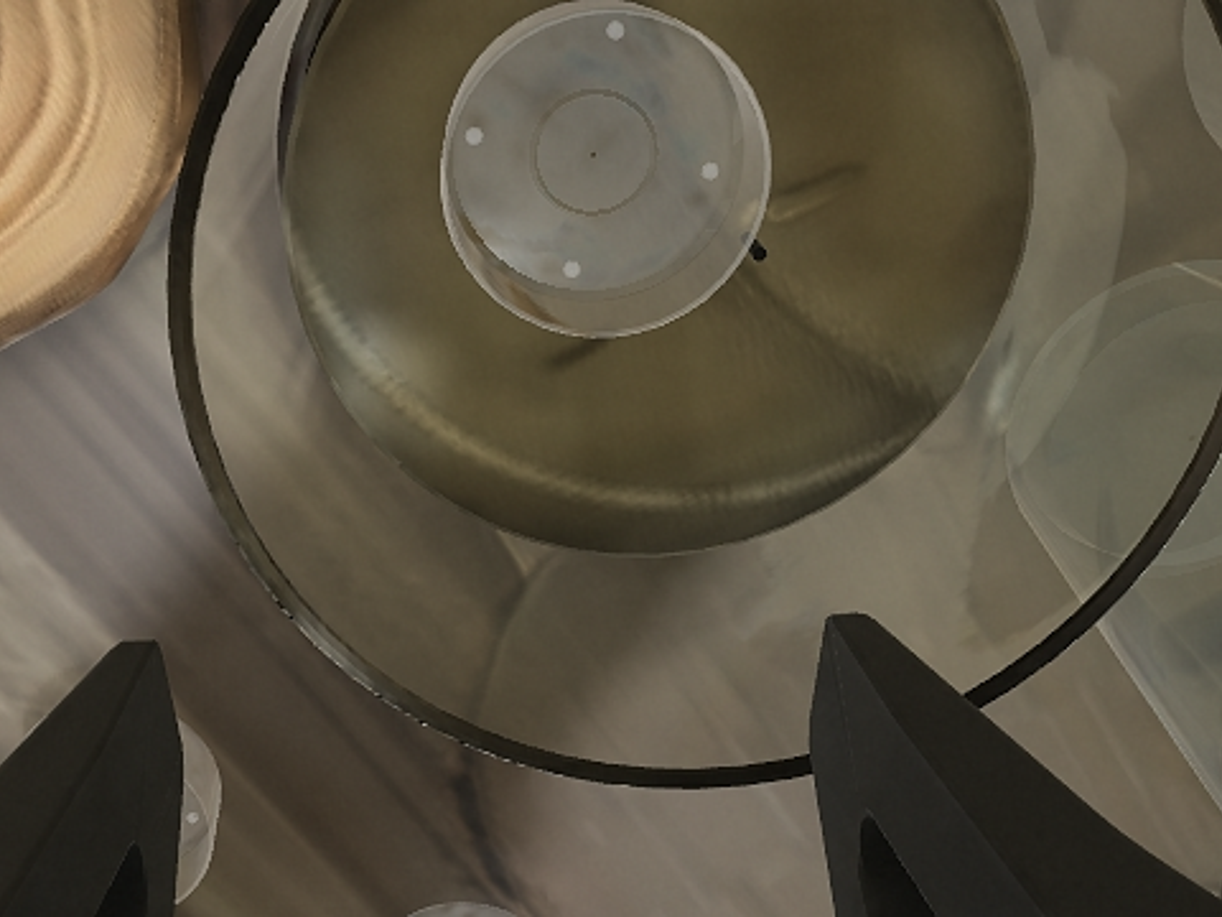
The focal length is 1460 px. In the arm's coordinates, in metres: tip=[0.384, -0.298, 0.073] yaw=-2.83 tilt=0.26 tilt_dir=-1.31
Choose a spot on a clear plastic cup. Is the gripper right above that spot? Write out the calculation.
Clear plastic cup: pixel (571, 80)
Where the gripper would land: (470, 351)
Gap right in the picture ~ 0.014 m
Gap up in the picture ~ 0.033 m
Picture right, in the arm's axes = (cos(yaw), sin(yaw)) = (cos(-2.83), sin(-2.83)) = (-0.952, -0.307)
Picture up, in the arm's axes = (-sin(yaw), cos(yaw)) = (0.307, -0.952)
Move = gap right * picture right + gap up * picture up = 0.014 * (-0.952, -0.307) + 0.033 * (0.307, -0.952) = (-0.003, -0.036) m
Goal = tip + move = (0.384, -0.298) + (-0.003, -0.036) = (0.381, -0.334) m
Distance to move = sqrt((-0.003)**2 + (-0.036)**2) = 0.036 m
Lined up (within 0.02 m)? 0.036 >= 0.02, so no
